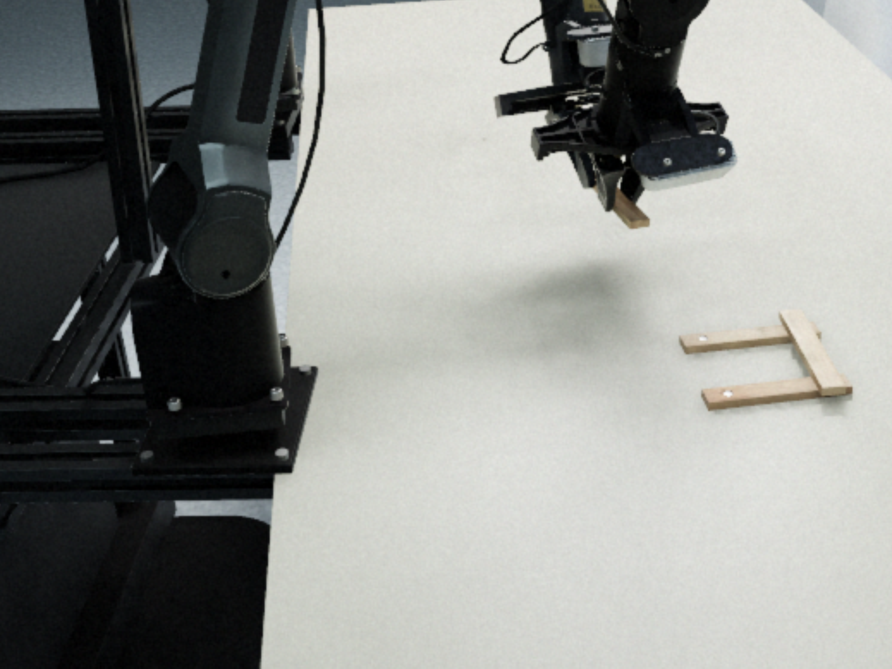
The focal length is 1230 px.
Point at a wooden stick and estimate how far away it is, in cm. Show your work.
Position in the image: (769, 391)
Opposite edges: (703, 400), (816, 387)
Size in the image = sqrt((816 - 703)^2 + (400 - 387)^2) = 114 px
Actual size ≈ 8.5 cm
Depth = focal length * actual size / size in the image = 1230 * 8.5 / 114 = 91.7 cm
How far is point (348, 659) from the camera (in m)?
0.70
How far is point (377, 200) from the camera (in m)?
1.22
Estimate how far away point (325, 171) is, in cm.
128.8
